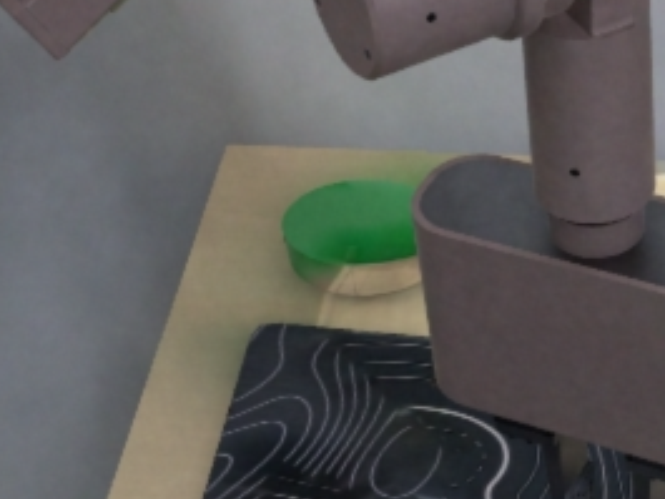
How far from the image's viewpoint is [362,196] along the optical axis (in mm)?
1329

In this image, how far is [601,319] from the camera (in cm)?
91.0

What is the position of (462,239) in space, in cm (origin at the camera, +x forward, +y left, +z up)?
(92.1, -5.0, 0.4)

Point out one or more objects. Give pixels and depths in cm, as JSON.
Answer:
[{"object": "green disc", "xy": [329, 241], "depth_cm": 129.1}]

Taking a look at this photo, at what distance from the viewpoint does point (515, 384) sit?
95.9cm

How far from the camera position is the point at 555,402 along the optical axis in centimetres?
95.4

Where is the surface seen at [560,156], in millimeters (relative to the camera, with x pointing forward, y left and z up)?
(871, -83, 34)

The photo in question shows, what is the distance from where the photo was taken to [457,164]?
3.140 ft

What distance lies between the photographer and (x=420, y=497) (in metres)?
1.129

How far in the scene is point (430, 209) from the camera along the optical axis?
93.7 centimetres

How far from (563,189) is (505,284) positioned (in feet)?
0.193

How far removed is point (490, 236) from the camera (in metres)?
0.920
